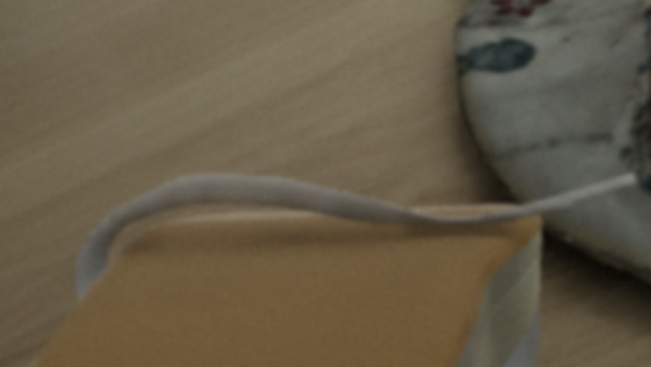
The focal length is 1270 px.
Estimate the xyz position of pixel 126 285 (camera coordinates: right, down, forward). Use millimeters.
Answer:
(-36, 18, 227)

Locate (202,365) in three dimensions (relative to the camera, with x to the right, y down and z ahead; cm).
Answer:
(-1.7, 2.5, 17.4)

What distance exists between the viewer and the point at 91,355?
183mm

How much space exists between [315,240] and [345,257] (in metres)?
0.020

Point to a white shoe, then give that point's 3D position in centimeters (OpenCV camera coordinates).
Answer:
[106, 230], at (-4.6, 1.0, 26.4)

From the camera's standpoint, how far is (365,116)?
434 millimetres

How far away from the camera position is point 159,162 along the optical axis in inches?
17.94

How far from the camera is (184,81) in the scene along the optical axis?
0.499 meters

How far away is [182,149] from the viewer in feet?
1.501

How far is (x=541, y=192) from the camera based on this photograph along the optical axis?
346mm

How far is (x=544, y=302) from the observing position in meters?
0.331

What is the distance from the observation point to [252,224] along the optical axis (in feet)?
0.916
